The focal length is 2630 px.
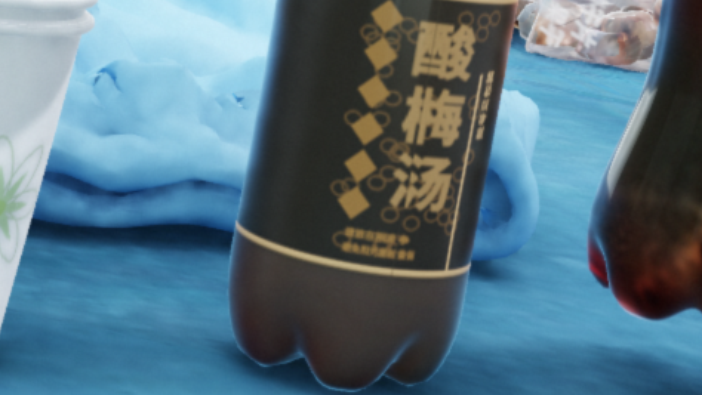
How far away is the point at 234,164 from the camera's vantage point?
756mm

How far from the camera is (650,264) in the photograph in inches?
26.78

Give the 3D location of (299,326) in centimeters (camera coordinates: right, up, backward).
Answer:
(-1.2, -3.1, -63.3)

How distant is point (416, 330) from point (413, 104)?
5.7cm

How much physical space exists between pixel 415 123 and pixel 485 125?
2.2 centimetres

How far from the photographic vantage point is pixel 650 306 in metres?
0.684

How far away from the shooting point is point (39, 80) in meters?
0.589

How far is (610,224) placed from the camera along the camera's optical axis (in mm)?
690

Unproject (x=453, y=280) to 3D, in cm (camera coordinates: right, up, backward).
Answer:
(2.5, -2.0, -64.1)

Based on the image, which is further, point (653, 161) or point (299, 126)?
point (653, 161)

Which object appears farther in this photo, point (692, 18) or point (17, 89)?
point (692, 18)

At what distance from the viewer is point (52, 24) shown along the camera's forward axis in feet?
1.920

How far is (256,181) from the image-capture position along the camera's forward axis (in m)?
0.639

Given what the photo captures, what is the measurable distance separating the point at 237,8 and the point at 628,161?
486 mm

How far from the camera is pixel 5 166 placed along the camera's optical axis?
59.0 centimetres

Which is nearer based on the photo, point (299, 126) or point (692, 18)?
point (299, 126)
